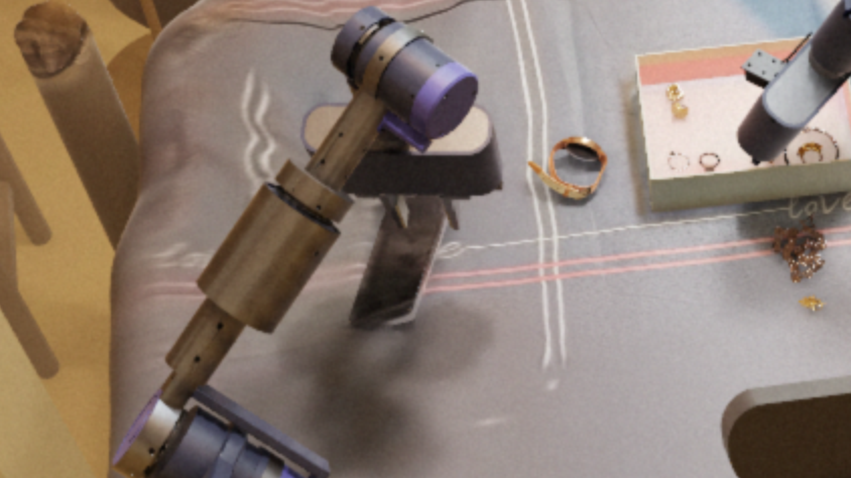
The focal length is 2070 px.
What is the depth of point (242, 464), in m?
1.594
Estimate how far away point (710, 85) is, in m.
2.054
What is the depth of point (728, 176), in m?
1.940
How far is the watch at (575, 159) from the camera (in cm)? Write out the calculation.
Real size ≈ 6.3 cm
Endpoints: (548, 187), (594, 141)
Size in pixels = √((594 − 548)² + (187 − 141)²) = 65 px
Distance from the camera = focal length × real size / size in pixels = 2070 × 6.3 / 65 = 200.6 cm
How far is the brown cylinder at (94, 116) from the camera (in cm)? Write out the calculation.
Real size ≈ 7.9 cm
Endpoints: (58, 134), (121, 104)
Size in pixels = √((121 − 58)² + (134 − 104)²) = 70 px
Distance from the camera = focal length × real size / size in pixels = 2070 × 7.9 / 70 = 233.6 cm
